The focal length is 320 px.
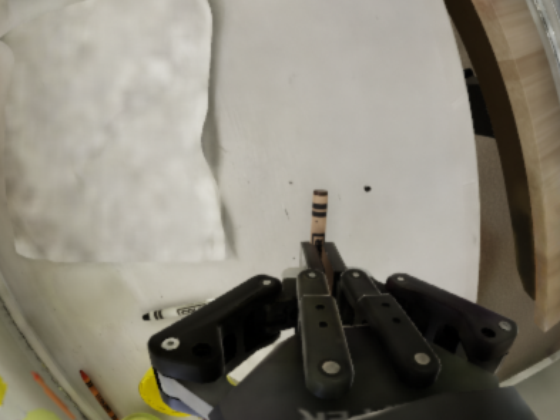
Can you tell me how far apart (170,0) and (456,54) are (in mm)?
199

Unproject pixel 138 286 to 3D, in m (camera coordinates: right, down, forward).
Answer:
(-0.113, 0.061, 0.231)

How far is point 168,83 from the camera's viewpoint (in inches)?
7.21

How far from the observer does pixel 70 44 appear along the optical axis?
169 millimetres

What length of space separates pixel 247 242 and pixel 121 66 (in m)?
0.151

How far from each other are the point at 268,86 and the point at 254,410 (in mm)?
180

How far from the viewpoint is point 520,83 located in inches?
9.12

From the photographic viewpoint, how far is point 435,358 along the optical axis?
0.233ft

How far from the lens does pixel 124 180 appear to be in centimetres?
20.3

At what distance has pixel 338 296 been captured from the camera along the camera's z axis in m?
0.132

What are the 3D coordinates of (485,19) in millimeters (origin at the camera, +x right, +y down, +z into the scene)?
(205, -192, 229)

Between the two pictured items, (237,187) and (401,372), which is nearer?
(401,372)

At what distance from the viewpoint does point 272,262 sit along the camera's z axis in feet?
0.748

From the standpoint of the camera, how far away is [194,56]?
0.179 m

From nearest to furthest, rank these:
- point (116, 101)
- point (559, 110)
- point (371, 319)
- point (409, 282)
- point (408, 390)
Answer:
point (408, 390) → point (371, 319) → point (409, 282) → point (116, 101) → point (559, 110)

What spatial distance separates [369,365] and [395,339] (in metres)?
0.010

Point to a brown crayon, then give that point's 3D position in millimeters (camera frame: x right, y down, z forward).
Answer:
(319, 229), at (20, 10, 161)

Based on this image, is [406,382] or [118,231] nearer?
[406,382]

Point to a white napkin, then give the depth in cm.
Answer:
(146,182), 20.4 cm
